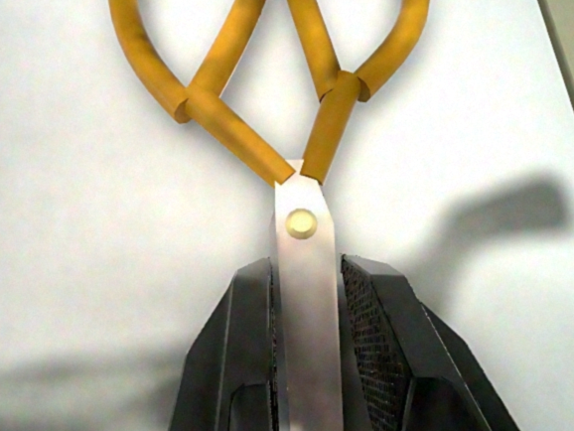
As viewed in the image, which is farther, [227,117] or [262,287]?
[227,117]

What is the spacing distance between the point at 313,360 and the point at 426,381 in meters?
0.042

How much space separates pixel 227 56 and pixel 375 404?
0.107 metres

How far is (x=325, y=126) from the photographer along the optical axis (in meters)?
0.112

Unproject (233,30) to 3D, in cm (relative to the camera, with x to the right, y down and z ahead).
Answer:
(-1.7, -5.9, 12.4)

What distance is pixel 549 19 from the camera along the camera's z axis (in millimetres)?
148

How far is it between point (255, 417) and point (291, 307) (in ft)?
0.137

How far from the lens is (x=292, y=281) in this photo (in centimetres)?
9.7

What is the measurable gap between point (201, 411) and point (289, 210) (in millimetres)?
61

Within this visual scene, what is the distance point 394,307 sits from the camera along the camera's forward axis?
0.211 feet

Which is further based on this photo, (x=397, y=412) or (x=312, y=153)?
(x=312, y=153)

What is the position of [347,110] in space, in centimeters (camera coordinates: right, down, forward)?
(1.8, -3.1, 11.5)

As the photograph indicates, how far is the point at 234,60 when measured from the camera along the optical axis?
124mm

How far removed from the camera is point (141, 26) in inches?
4.96

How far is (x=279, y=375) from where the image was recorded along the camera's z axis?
0.090 m

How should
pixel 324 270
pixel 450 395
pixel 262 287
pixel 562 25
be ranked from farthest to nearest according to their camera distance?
pixel 562 25, pixel 324 270, pixel 262 287, pixel 450 395

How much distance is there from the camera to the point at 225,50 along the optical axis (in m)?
0.121

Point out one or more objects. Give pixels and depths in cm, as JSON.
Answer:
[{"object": "orange handled scissors", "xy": [297, 311], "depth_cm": 9.4}]
